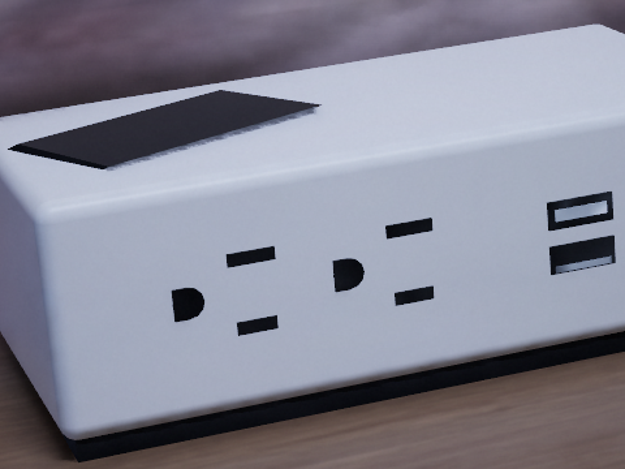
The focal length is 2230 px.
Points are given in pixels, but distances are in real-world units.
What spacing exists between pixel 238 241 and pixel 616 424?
0.07 meters

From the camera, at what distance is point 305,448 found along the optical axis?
15.46 inches

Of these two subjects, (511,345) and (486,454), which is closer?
(486,454)

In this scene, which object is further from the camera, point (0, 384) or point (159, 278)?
point (0, 384)

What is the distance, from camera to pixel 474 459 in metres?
0.38

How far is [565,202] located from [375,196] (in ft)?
0.12

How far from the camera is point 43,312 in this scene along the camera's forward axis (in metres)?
0.39

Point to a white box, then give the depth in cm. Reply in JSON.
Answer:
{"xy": [470, 158], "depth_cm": 40.1}

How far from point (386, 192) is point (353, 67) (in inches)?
2.63

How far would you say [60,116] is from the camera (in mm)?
438

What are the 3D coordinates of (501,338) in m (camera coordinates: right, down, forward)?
(0.035, 0.019, 0.412)

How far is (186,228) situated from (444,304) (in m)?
0.05

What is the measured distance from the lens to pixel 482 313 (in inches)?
16.12

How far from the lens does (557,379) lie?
0.41 metres

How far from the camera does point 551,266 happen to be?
0.41 metres

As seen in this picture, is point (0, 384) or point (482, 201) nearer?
point (482, 201)

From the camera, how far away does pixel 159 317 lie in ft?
1.28

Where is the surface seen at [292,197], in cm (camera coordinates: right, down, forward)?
(-0.4, -0.7, 39.2)
